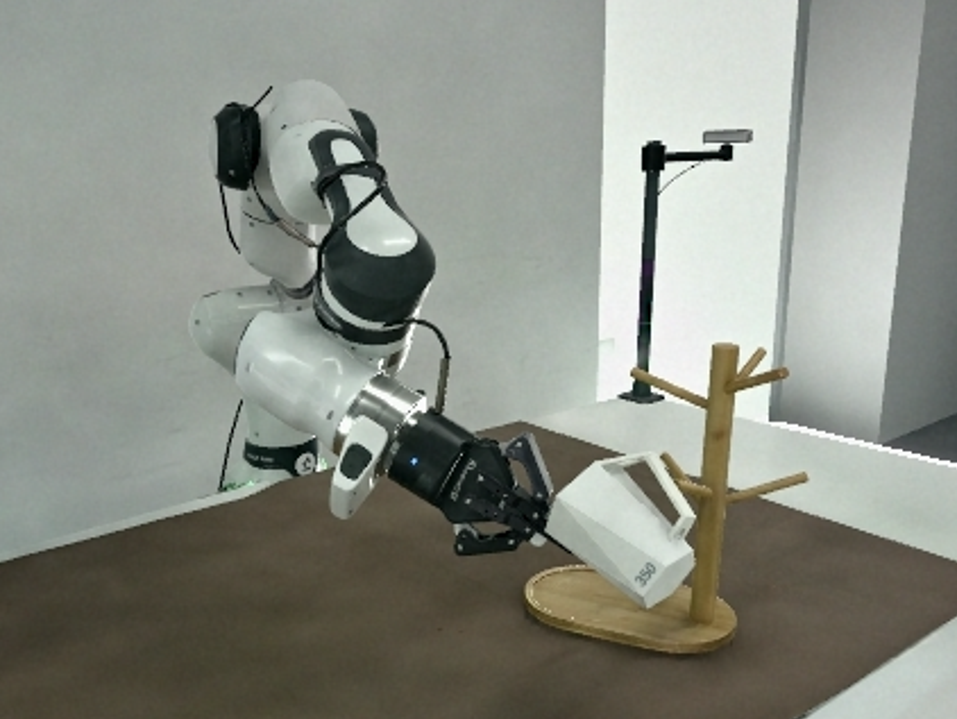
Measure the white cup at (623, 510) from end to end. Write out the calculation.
Real span ≈ 11.6 cm
Edges: (578, 475), (693, 565)
Span in the image = √((693 − 578)² + (565 − 475)²) = 146 px
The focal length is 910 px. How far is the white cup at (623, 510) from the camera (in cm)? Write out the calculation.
Depth = focal length × real span ÷ span in the image = 910 × 11.6 ÷ 146 = 72.3 cm
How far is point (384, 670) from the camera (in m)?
0.873
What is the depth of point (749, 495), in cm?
87.3
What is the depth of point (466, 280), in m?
2.249
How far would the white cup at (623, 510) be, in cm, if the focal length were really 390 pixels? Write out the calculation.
Depth = focal length × real span ÷ span in the image = 390 × 11.6 ÷ 146 = 31.0 cm
